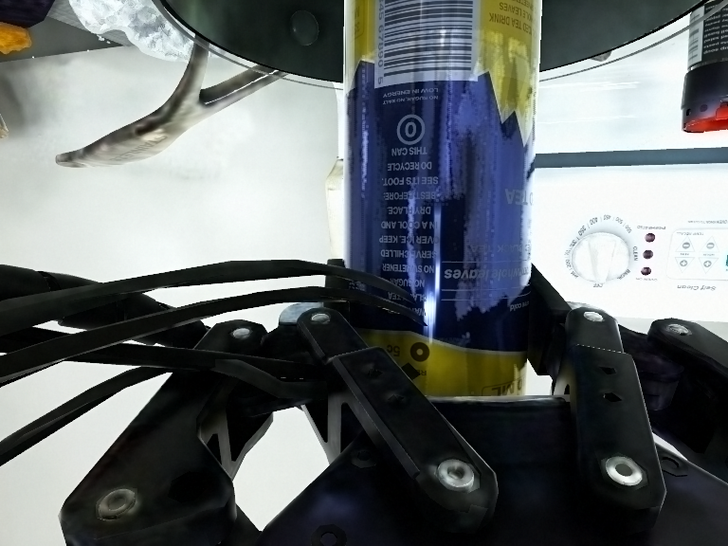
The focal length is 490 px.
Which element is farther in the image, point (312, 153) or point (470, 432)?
point (312, 153)

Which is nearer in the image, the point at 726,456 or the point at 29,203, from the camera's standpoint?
the point at 726,456

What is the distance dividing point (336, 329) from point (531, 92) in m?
0.08

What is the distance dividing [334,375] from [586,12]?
6.97 inches

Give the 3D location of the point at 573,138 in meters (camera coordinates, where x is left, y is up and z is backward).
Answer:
(-0.225, 0.144, -0.532)

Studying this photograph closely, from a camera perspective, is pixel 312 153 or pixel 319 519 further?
pixel 312 153

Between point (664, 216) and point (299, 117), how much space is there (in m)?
0.59

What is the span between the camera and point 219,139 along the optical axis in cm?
89.7

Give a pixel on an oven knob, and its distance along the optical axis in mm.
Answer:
[586, 254], 499 mm

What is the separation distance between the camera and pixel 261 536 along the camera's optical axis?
73 mm

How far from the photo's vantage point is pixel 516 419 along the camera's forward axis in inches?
3.71

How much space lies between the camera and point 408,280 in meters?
0.13

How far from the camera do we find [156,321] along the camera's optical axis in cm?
7.8

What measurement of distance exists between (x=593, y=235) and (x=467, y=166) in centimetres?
42.3

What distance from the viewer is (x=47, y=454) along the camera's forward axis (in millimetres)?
1066

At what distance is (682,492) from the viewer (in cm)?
8.0

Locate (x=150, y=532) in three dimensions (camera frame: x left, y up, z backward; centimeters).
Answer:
(3.0, -3.6, -6.9)

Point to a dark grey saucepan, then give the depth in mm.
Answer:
(270,45), 202 mm

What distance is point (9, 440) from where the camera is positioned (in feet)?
0.29
